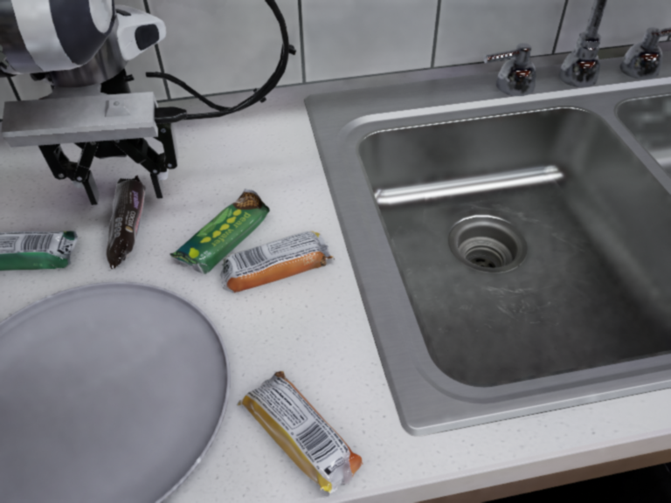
Let me know the depth of the surface at x=169, y=229. Answer in inches. Answer in a sentence.

The surface at x=169, y=229 lies at roughly 28.4 inches from the camera.

which one is more distant the orange snack bar seen at x=234, y=274 or the faucet handle seen at x=522, y=58
Answer in a sentence.

Comparing the orange snack bar seen at x=234, y=274 with the faucet handle seen at x=522, y=58, the object at greater depth is the faucet handle.

The orange snack bar seen at x=234, y=274 to the faucet handle seen at x=522, y=58, how far (inches)? Answer in a sentence.

distance from the orange snack bar seen at x=234, y=274 to the faucet handle seen at x=522, y=58 is roughly 20.8 inches

the depth at the green yellow snack bar seen at x=209, y=242 (inches)? Answer in a sentence.

Measured from the camera, the green yellow snack bar seen at x=209, y=242 is 26.6 inches away.

please estimate depth for the faucet spout seen at x=591, y=30
Answer in inches. Answer in a sentence.

The faucet spout seen at x=591, y=30 lies at roughly 34.0 inches from the camera.

Check the photo: how much farther is the surface at x=593, y=195 than the surface at x=263, y=434 (inches)? Answer in a sentence.

Along the optical axis, the surface at x=593, y=195 is offset behind the surface at x=263, y=434 by 14.2 inches.

What's the distance from my viewpoint to the dark brown snack bar seen at x=119, y=224 (inches)? Answer in a sentence.

The dark brown snack bar seen at x=119, y=224 sits 26.9 inches from the camera.

